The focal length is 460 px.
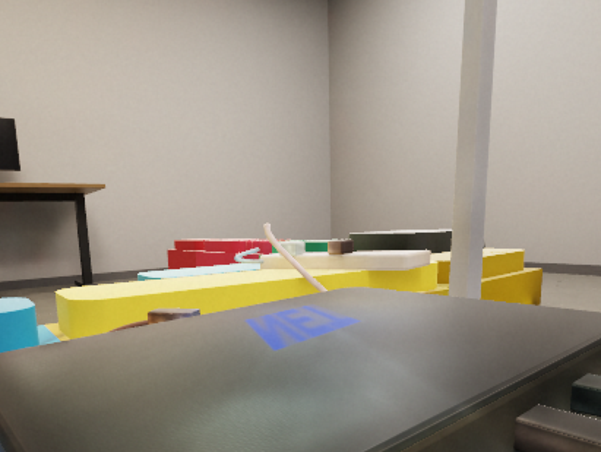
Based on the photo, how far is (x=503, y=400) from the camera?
0.107 metres

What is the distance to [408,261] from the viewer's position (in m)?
0.662

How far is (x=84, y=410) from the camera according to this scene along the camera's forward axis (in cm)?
9.4

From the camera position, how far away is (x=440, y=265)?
826mm

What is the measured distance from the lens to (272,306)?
0.225 metres

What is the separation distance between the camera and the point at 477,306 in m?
0.216

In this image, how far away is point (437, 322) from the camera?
18.2cm

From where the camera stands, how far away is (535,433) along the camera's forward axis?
0.353 ft
